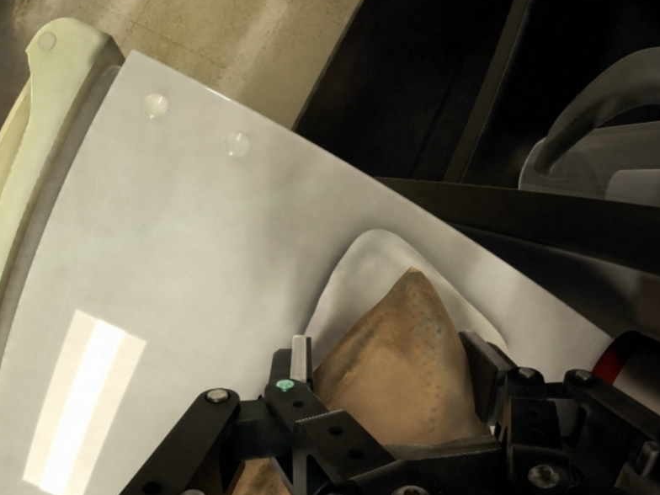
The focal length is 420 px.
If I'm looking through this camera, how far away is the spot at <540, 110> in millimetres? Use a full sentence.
By my estimate, the spot at <540, 110> is 347 millimeters from the camera.
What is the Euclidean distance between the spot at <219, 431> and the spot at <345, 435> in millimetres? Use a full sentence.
As the crow flies, the spot at <219, 431> to the spot at <345, 435> is 31 millimeters.
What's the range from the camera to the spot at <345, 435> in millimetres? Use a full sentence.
The camera sees the spot at <345, 435> at a depth of 84 millimeters.
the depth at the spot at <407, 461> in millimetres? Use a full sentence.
The estimated depth of the spot at <407, 461> from the camera is 72 millimeters.
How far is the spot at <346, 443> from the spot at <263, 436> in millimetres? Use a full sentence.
The actual distance between the spot at <346, 443> and the spot at <263, 436> is close to 34 millimeters.
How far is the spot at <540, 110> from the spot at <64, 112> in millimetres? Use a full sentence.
The Euclidean distance from the spot at <540, 110> to the spot at <64, 112> measures 373 millimeters.
